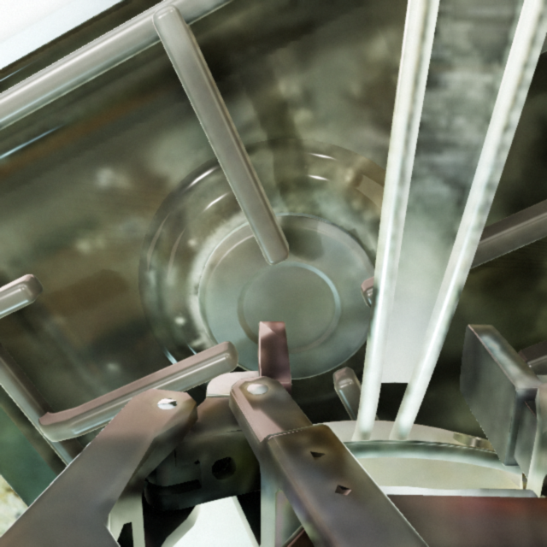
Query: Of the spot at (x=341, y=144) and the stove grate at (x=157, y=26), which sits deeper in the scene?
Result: The spot at (x=341, y=144) is deeper.
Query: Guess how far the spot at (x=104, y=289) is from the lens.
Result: The camera is 10.4 inches from the spot at (x=104, y=289).
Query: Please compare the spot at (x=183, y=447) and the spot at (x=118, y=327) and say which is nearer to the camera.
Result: That's the spot at (x=183, y=447).
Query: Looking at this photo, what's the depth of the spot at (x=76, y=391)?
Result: Depth: 11.0 inches.
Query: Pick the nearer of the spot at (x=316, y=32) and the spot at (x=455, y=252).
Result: The closer one is the spot at (x=455, y=252).
